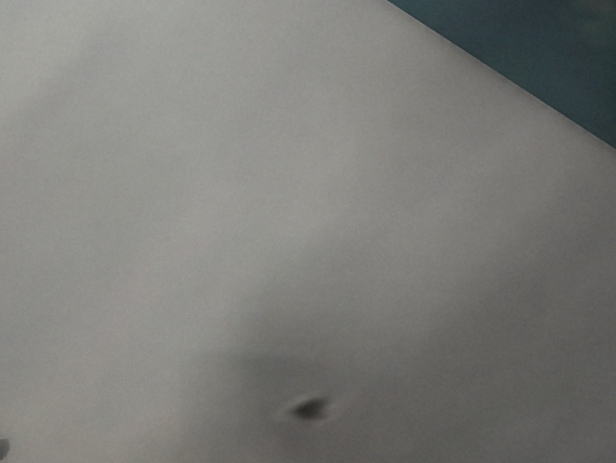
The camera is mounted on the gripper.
Q1. How far back from the lens is point (x=591, y=33) (millimetres)? Number only.
A1. 121

Q2. How far back from the lens is point (x=547, y=83) (millimetres)? Number only.
A2. 125

Q3. How far back from the lens is point (x=439, y=0) (millimetres)? Number only.
A3. 120

